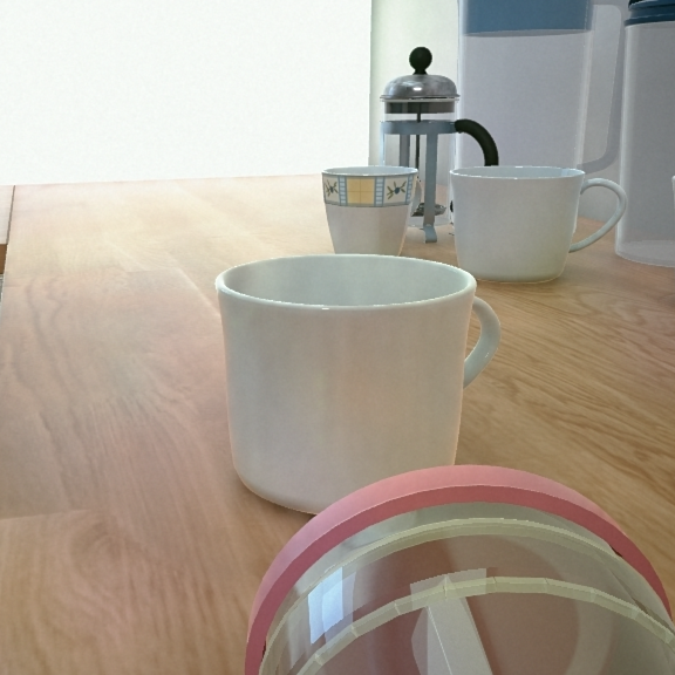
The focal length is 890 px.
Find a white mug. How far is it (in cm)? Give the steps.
Location: (539, 204)
Edge pixels: (453, 225), (614, 225)
Span in pixels = 614 - 453 = 161 px
Physical span: about 12.1 cm
Distance from the camera = focal length * physical span / span in pixels = 890 * 12.1 / 161 = 66.9 cm
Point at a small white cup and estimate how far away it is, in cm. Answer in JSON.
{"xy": [372, 224], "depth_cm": 75.4}
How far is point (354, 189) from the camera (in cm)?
74.6
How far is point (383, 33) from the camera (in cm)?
155.5
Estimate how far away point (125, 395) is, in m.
0.46
